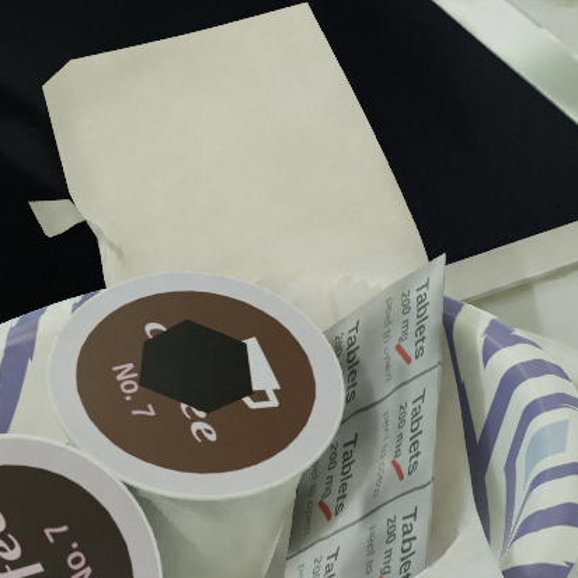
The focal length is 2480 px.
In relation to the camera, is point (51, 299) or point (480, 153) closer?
point (480, 153)

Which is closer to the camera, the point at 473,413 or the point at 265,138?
the point at 473,413

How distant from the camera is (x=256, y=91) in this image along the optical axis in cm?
47.8

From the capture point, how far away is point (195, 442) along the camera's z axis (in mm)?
407

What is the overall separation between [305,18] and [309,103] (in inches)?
0.70

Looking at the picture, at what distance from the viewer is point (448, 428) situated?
434 mm

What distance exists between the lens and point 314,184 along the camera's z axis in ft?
1.543

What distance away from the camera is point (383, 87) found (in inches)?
29.44

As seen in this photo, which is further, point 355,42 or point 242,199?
point 355,42

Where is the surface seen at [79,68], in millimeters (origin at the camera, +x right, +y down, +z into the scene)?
(-41, -43, 479)

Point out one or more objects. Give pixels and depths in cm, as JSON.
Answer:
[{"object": "coffee pod", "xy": [184, 432], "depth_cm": 40.8}]

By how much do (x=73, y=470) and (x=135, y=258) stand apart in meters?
0.084

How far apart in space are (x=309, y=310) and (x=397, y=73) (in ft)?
0.911

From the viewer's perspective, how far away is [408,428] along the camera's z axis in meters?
0.420

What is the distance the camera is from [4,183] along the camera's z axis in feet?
2.584

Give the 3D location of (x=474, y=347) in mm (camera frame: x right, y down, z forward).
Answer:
(33, 10, 442)

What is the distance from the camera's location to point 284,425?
1.351 feet

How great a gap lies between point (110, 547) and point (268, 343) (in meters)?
0.048
